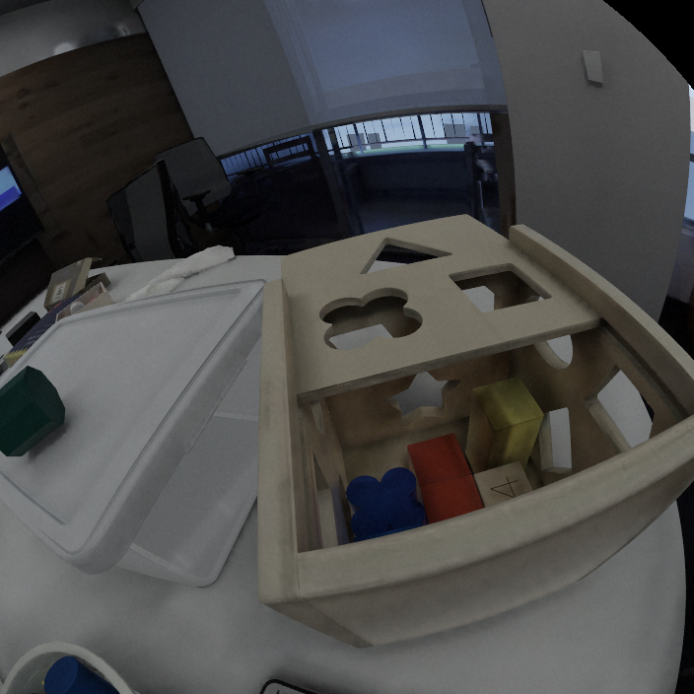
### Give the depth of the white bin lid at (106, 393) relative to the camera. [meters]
0.170 m.

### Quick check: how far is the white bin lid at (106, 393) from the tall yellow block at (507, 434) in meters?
0.222 m.

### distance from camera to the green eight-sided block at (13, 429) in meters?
0.120 m.

